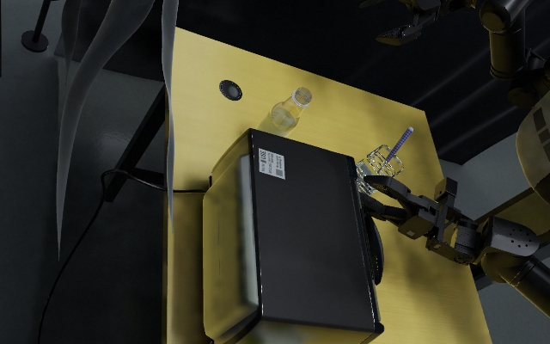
the spoon at pixel (408, 131) depth (from camera) (m)	1.34
distance from the grey strip at pixel (131, 12) to the spoon at pixel (408, 131) (m)	0.71
measured depth of the black power cord at pixel (123, 171) (m)	1.04
the clear container at pixel (276, 122) distance from lens (m)	1.19
the grey strip at pixel (131, 12) depth from viewpoint (m)	1.36
depth of the spot at pixel (25, 313) (m)	1.53
nearest to cam (the black electric oven at pixel (288, 287)|the spot at pixel (493, 221))	black electric oven at pixel (288, 287)
the spot at pixel (106, 225) depth (m)	1.78
